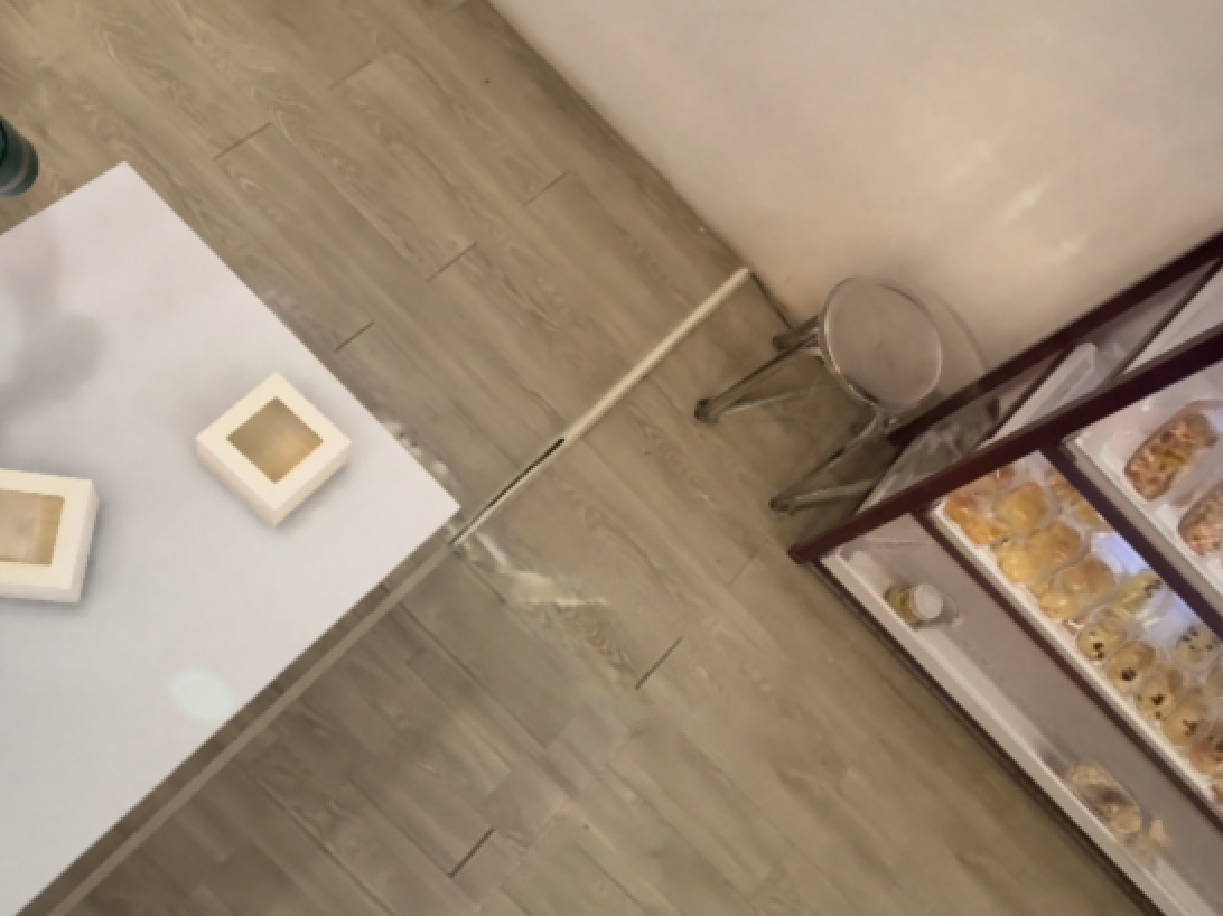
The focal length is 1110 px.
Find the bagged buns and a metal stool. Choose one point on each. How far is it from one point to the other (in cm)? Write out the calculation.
Bagged buns: at (1136, 657), depth ≈ 207.9 cm
Metal stool: at (901, 334), depth ≈ 222.0 cm
Difference in the image plane ≈ 74.3 cm
Depth difference = 222.0 − 207.9 = 14.1 cm
Distance = √(difference in the image plane² + depth difference²) = √(74.3² + 14.1²) = 75.6 cm
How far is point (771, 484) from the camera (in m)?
2.562
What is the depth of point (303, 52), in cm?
247.1
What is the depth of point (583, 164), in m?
2.641
